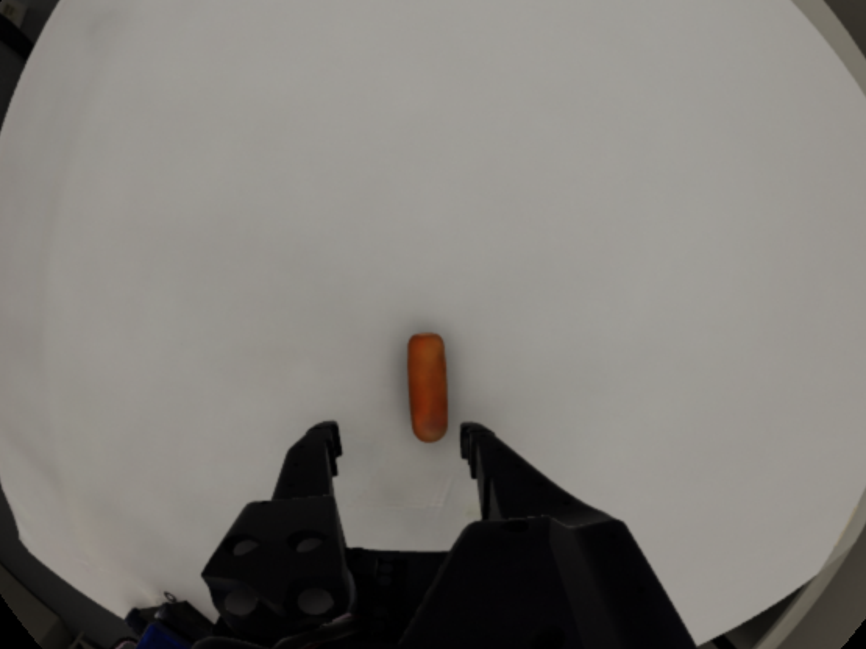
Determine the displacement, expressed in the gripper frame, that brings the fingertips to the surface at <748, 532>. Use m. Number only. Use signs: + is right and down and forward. (0.285, 0.178, 0.052)
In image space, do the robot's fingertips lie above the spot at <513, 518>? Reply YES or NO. YES
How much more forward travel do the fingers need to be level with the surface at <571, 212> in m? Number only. 0.045
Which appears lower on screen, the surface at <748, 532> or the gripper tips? the surface at <748, 532>
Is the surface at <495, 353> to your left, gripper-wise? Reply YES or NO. NO
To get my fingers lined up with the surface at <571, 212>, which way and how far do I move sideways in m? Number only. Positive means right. 0.064
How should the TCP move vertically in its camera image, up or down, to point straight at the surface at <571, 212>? up
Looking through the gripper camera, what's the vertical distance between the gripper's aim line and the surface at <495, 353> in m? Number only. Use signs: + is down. -0.016
